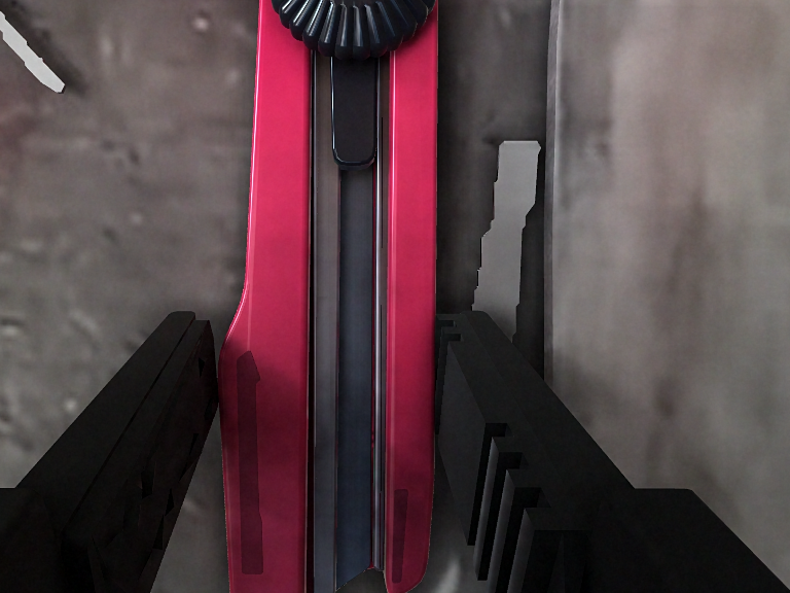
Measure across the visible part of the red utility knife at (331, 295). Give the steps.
Actual span ~ 2.7 cm
Opposite edges: (241, 295), (436, 297)
Span in pixels = sqrt((436 - 241)**2 + (297 - 295)**2) = 195 px
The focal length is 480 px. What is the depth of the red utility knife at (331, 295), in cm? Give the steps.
Distance = focal length * actual span / span in pixels = 480 * 2.7 / 195 = 6.6 cm
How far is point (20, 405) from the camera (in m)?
0.078
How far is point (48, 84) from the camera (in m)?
0.075
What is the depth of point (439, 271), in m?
0.079
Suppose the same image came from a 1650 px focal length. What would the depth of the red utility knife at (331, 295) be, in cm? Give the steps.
Distance = focal length * actual span / span in pixels = 1650 * 2.7 / 195 = 22.8 cm
